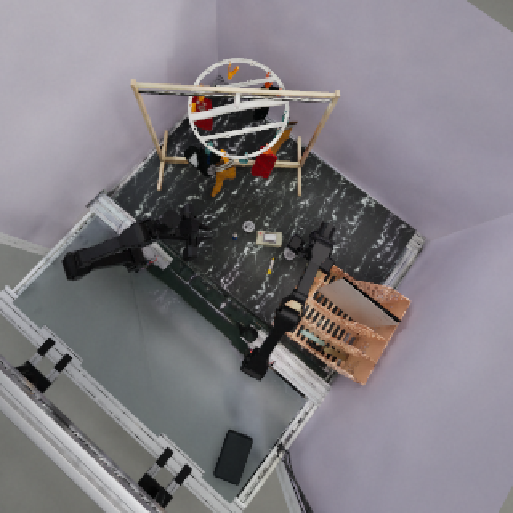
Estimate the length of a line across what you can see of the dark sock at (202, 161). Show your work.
Physical size ~ 12.0 cm
Edges: (184, 155), (216, 167)
Apparent size = sqrt((216 - 184)**2 + (167 - 155)**2) = 34 px
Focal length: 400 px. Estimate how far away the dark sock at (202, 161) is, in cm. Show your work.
Depth = focal length * physical size / apparent size = 400 * 12.0 / 34 = 141.2 cm
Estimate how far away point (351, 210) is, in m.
1.730
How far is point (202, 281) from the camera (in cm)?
162.3
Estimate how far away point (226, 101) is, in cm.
181.7
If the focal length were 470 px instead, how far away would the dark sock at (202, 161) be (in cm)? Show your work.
Depth = focal length * physical size / apparent size = 470 * 12.0 / 34 = 165.9 cm
